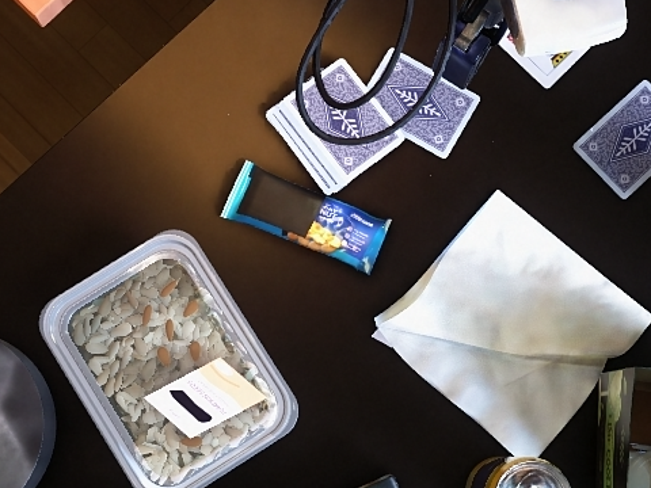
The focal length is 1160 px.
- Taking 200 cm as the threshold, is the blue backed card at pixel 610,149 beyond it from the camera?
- Nope.
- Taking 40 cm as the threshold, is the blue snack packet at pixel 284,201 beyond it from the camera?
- Yep.
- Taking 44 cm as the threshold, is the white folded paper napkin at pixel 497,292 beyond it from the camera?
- Yep.
